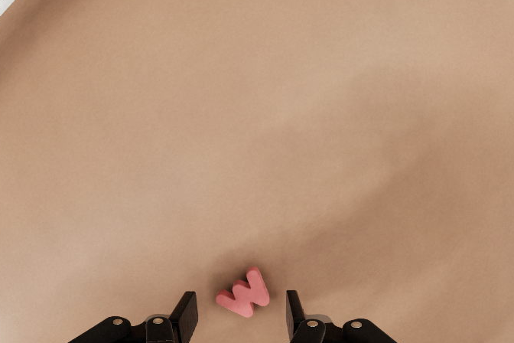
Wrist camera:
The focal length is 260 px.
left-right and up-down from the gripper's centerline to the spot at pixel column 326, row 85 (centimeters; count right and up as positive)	5.4, 13.7
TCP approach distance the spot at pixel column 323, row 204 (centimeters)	1.2
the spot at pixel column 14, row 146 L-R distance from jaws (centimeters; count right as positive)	-20.4
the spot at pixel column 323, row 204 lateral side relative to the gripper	right
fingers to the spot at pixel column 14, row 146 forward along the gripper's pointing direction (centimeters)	1.1
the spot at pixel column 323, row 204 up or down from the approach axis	up
